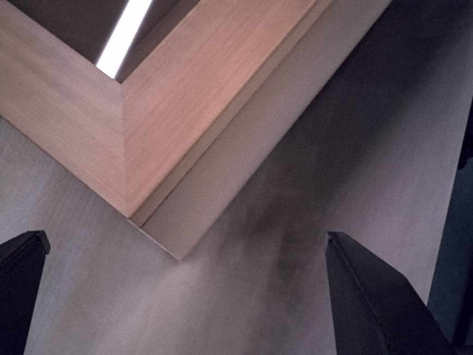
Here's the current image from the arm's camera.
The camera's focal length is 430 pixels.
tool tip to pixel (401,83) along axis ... 0.12 m
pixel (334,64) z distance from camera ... 0.19 m
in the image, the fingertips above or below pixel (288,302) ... above
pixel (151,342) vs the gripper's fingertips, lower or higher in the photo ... lower
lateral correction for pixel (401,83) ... right by 0.09 m
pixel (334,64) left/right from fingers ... right by 0.05 m
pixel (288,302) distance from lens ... 0.17 m
